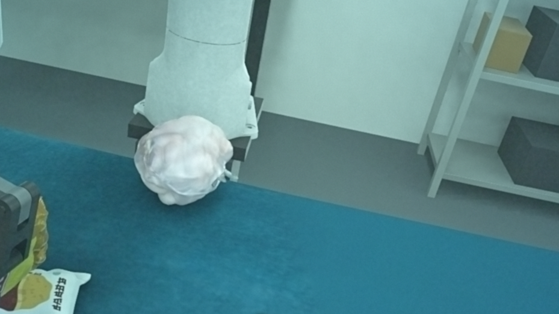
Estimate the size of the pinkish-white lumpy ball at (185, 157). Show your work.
Physical size ~ 11.1 cm
Edge pixels: (142, 179), (226, 138)
Size in the image = sqrt((226 - 142)**2 + (179 - 138)**2) = 93 px
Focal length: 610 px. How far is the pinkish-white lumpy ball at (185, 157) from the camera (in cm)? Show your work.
Depth = focal length * physical size / size in the image = 610 * 11.1 / 93 = 72.8 cm
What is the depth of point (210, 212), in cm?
73.5
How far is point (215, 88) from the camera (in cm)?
82.6
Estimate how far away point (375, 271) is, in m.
0.69
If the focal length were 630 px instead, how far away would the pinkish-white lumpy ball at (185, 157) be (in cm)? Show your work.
Depth = focal length * physical size / size in the image = 630 * 11.1 / 93 = 75.2 cm
